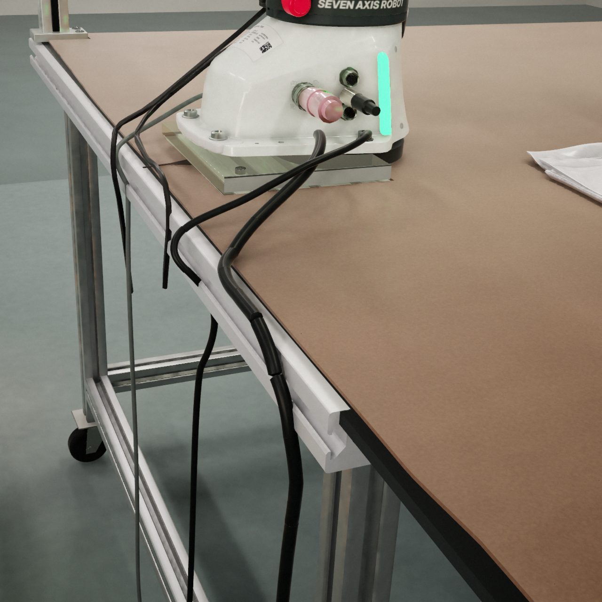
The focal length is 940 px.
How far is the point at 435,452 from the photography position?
0.460 m

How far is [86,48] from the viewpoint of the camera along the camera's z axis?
132.8 cm

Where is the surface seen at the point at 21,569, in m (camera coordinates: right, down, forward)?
(-0.428, 0.411, 1.434)

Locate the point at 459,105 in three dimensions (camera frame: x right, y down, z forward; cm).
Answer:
(19.0, -23.4, 112.1)

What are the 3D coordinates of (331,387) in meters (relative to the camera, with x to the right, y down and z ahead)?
(0.017, 0.049, 0.527)

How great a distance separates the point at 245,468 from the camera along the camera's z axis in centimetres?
169.4

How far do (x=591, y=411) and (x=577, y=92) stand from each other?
81.3cm

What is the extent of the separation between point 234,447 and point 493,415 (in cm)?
129.5

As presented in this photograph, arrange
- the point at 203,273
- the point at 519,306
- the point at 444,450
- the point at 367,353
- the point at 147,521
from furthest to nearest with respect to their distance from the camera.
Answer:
the point at 147,521, the point at 203,273, the point at 519,306, the point at 367,353, the point at 444,450

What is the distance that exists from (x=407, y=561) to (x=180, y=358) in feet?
1.762

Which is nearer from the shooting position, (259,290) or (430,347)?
(430,347)

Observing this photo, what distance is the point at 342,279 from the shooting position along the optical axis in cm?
64.6

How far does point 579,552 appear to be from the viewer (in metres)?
0.391

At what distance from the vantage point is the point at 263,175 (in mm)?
801

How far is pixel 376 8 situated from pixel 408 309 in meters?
0.341

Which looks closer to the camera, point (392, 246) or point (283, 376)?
point (283, 376)

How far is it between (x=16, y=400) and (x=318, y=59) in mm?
1260

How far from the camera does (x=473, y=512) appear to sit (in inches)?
16.23

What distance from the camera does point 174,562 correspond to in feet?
4.001

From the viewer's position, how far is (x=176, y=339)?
2.127 metres

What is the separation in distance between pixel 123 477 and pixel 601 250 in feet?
2.845

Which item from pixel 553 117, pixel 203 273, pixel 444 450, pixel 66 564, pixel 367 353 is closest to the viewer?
pixel 444 450

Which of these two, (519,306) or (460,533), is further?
(519,306)
